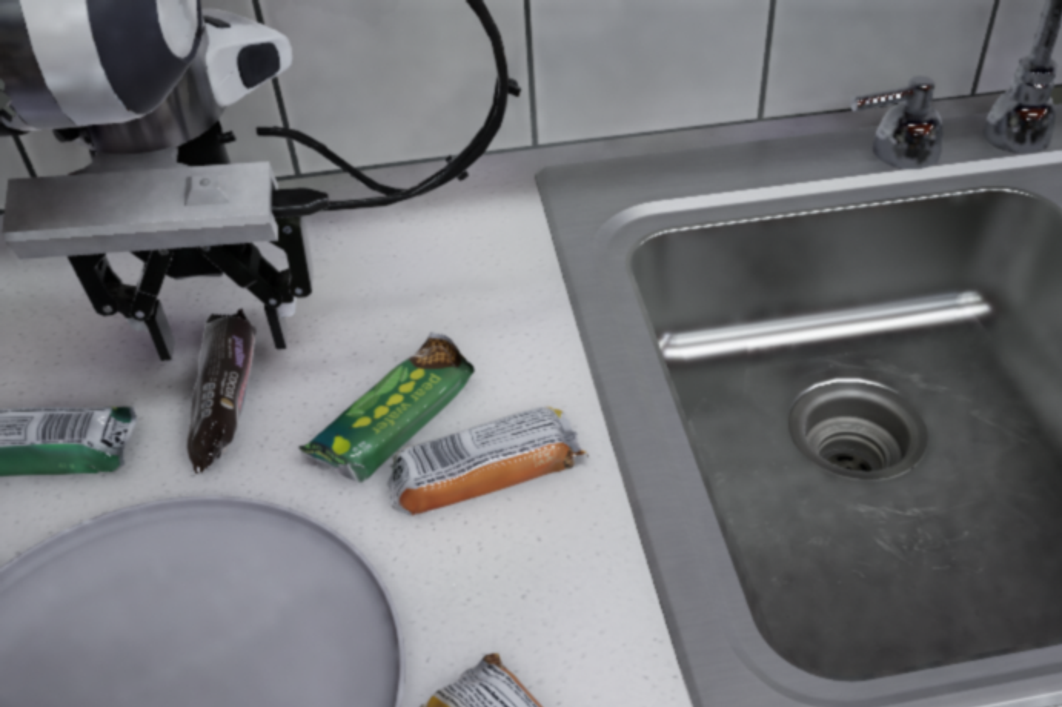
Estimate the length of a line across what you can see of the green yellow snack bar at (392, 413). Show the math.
Actual size: about 4.3 cm
Opposite edges: (370, 388), (412, 437)
Size in the image = sqrt((412 - 370)^2 + (437 - 388)^2) = 65 px
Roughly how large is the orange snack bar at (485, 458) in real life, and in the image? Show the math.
Actual size: about 12.1 cm
Opposite edges: (389, 488), (572, 431)
Size in the image = sqrt((572 - 389)^2 + (488 - 431)^2) = 192 px
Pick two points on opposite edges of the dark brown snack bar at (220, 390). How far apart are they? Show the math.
Actual size: about 3.2 cm
Opposite edges: (195, 386), (245, 395)
Size in the image = sqrt((245 - 195)^2 + (395 - 386)^2) = 51 px
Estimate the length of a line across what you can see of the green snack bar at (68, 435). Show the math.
Actual size: about 4.4 cm
Opposite edges: (68, 407), (69, 474)
Size in the image = sqrt((69 - 68)^2 + (474 - 407)^2) = 67 px
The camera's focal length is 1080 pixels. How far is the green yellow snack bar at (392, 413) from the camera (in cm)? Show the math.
Depth = focal length * actual size / size in the image = 1080 * 4.3 / 65 = 71.4 cm
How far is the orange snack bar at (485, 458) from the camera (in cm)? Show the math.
Depth = focal length * actual size / size in the image = 1080 * 12.1 / 192 = 68.1 cm
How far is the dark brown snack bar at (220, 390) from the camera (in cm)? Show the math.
Depth = focal length * actual size / size in the image = 1080 * 3.2 / 51 = 67.8 cm
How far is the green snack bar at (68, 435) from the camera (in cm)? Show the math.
Depth = focal length * actual size / size in the image = 1080 * 4.4 / 67 = 70.9 cm
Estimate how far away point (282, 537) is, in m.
0.63
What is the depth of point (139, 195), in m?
0.55
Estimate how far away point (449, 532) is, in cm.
64.4
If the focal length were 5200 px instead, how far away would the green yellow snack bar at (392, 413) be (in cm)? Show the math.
Depth = focal length * actual size / size in the image = 5200 * 4.3 / 65 = 344.0 cm
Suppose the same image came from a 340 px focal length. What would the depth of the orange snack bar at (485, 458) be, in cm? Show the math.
Depth = focal length * actual size / size in the image = 340 * 12.1 / 192 = 21.4 cm
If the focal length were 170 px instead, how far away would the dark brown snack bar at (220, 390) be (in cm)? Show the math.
Depth = focal length * actual size / size in the image = 170 * 3.2 / 51 = 10.7 cm
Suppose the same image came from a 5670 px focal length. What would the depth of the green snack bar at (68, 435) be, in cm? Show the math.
Depth = focal length * actual size / size in the image = 5670 * 4.4 / 67 = 372.4 cm
